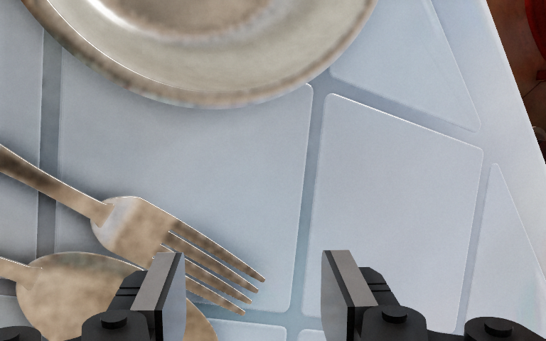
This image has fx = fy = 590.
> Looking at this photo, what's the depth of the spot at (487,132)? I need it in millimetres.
Close to 311 mm.
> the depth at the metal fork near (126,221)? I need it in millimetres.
It's 225 mm away.
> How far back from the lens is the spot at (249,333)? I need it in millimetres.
The depth is 264 mm.
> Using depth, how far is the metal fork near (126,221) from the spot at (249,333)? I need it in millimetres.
Straight line: 80 mm.
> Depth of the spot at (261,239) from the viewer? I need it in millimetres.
Somewhere near 257 mm.
